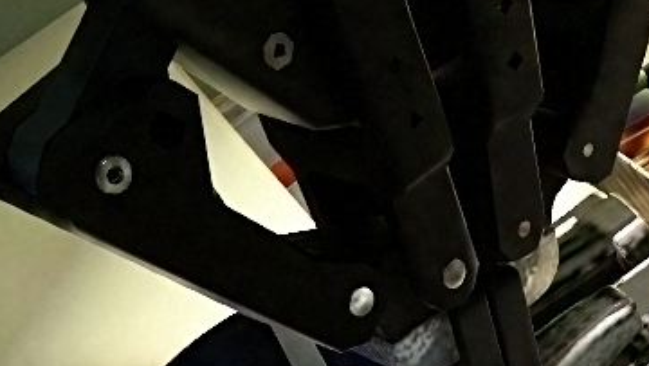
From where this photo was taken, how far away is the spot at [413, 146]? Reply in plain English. The depth is 21.3 cm.
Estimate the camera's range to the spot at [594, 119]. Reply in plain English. About 24.1 cm.
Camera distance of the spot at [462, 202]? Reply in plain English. About 24.1 cm.
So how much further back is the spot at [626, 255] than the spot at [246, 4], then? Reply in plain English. Just about 45.3 cm.
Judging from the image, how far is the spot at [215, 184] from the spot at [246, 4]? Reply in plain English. Best guess: 38.3 cm.
